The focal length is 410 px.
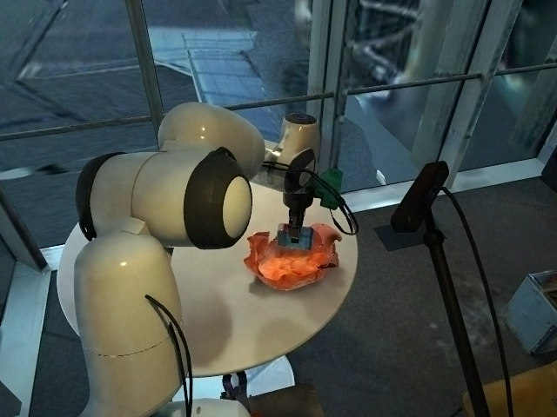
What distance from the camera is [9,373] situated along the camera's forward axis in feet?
6.674

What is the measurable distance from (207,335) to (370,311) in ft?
4.933

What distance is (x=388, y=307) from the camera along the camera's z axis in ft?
7.711

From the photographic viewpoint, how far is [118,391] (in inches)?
16.81

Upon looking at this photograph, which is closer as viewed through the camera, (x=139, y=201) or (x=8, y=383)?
(x=139, y=201)

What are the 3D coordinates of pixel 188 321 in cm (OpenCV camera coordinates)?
(-23.4, 29.3, 106.2)

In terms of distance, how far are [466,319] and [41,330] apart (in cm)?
234.5

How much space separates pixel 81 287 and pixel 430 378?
80.85 inches

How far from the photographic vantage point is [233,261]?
1215 mm

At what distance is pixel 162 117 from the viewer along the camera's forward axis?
2085mm

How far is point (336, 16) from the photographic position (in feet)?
6.896

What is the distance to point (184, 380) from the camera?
1.423 feet

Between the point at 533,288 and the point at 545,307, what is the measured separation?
0.098m

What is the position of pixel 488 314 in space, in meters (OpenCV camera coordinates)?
(1.196, 0.602, 2.326)

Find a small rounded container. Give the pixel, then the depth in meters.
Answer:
[308,246], 1.080 meters

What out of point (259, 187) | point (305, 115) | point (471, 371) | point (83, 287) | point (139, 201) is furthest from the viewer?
point (259, 187)

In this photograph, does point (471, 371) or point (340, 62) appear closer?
point (471, 371)

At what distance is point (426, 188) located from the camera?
614 mm

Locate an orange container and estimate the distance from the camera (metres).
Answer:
(299,262), 1.211 metres
